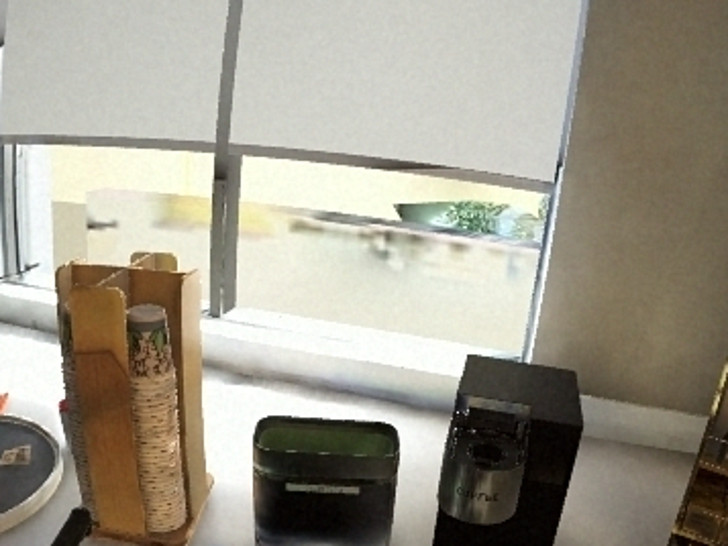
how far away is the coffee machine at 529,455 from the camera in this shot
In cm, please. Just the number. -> 92.6
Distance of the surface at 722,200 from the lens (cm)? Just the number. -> 133.3
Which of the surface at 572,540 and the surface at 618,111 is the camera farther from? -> surface at 618,111
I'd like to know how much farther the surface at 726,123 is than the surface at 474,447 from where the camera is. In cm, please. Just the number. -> 40.0
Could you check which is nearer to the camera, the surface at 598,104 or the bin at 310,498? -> bin at 310,498
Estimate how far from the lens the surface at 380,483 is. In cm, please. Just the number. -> 98.9
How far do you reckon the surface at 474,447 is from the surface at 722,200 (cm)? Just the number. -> 91.1
